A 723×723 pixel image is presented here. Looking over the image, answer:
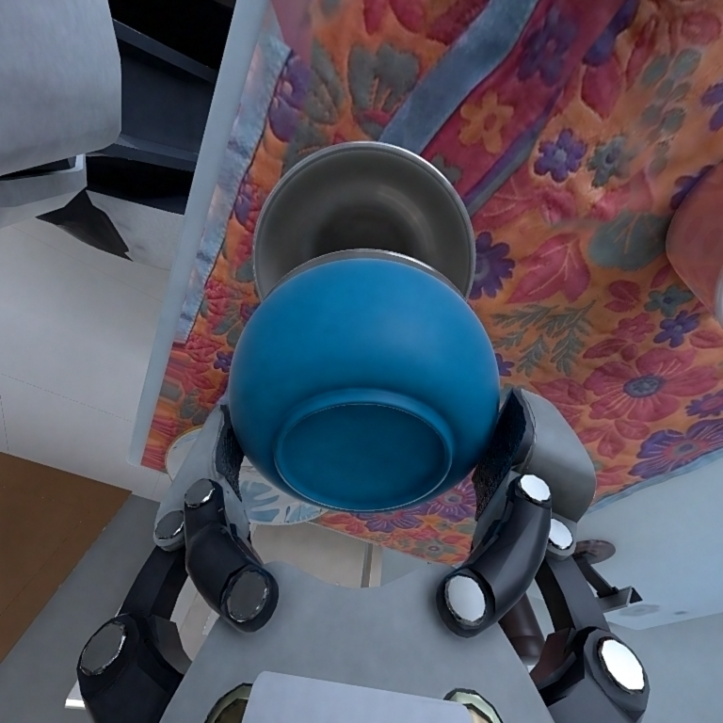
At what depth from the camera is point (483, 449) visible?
9.8 cm

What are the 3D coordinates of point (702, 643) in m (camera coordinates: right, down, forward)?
(0.844, 0.697, 0.653)

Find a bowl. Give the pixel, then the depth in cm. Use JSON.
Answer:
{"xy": [396, 346], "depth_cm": 7.5}

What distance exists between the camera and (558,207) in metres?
0.178

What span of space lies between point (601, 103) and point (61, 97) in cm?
28.7

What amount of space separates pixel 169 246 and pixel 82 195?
0.522 feet

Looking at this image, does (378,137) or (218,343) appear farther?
(218,343)

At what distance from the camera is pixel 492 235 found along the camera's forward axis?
190 millimetres

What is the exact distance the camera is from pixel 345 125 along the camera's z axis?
162 millimetres

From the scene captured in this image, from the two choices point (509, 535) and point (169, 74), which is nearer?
point (509, 535)

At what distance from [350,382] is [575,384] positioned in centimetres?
28.3

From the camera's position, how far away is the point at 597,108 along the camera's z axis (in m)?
0.152

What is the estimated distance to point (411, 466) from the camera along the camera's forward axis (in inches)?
3.87

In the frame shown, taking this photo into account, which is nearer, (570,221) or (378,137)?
(378,137)

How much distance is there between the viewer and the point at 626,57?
141 mm

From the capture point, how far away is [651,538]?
445 mm

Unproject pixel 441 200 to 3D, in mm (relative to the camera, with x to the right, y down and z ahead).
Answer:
(43, -88, 144)

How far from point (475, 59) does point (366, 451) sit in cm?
20.7
